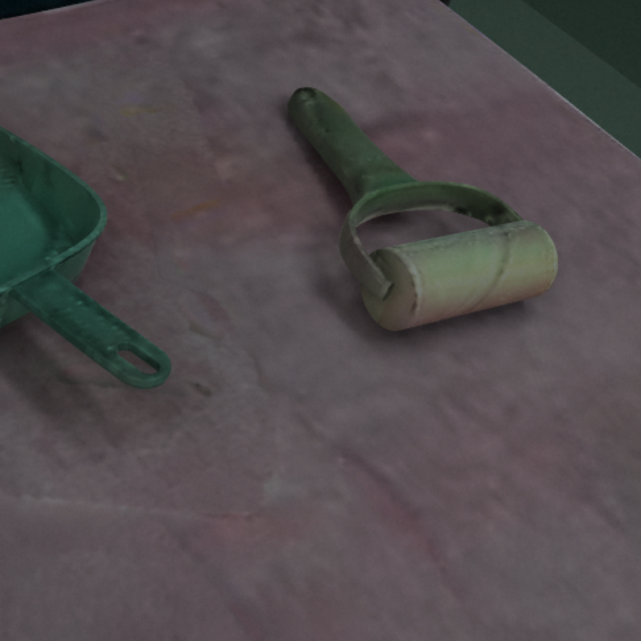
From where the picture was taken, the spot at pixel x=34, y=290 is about 0.501 meters away.
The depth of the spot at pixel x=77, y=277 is 0.554 meters.
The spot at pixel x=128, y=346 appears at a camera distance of 0.492 meters.
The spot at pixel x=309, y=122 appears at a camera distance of 0.692 meters.
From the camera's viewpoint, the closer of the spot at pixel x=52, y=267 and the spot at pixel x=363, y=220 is the spot at pixel x=52, y=267.
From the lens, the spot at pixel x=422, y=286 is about 0.582 meters away.
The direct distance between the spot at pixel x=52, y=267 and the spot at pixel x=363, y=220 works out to 0.191 meters.
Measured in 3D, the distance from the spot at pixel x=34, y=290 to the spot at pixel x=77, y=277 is 0.054 meters.
